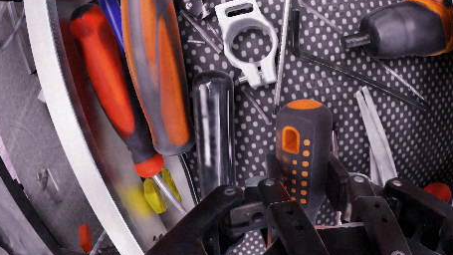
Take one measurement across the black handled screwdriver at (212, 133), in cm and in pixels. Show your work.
True size ≈ 2.2 cm
Endpoints: (195, 134), (233, 133)
Size in the image = √((233 - 195)² + (134 - 133)²) = 38 px
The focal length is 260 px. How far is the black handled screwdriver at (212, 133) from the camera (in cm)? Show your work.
Distance from the camera = focal length × true size / size in the image = 260 × 2.2 / 38 = 15.1 cm
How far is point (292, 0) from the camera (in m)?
0.132
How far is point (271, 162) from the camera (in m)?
0.143
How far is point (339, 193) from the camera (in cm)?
13.0
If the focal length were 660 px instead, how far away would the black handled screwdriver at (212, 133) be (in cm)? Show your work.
Distance from the camera = focal length × true size / size in the image = 660 × 2.2 / 38 = 38.2 cm
